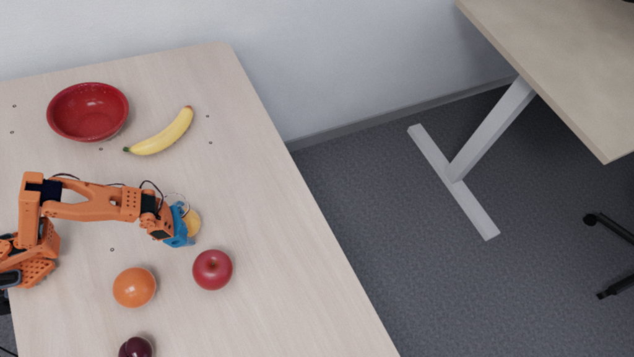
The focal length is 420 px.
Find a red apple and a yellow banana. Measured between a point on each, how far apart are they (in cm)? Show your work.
Red apple: pixel (206, 273), depth ≈ 76.2 cm
Yellow banana: pixel (187, 117), depth ≈ 98.6 cm
Offset in the image plane ≈ 33.0 cm
Depth offset = 98.6 - 76.2 = 22.4 cm
Distance = √(offset in the image plane² + depth offset²) = √(33.0² + 22.4²) = 39.9 cm
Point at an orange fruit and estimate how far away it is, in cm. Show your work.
Pixel: (128, 282)
Edges: (134, 267), (134, 308)
Size in the image = 308 - 267 = 41 px
Physical size ≈ 7.1 cm
Distance = focal length × physical size / size in the image = 420 × 7.1 / 41 = 72.7 cm
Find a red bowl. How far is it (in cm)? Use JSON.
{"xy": [104, 118], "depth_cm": 98.0}
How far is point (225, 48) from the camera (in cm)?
117.1
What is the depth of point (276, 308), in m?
0.821
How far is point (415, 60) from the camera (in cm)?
181.3
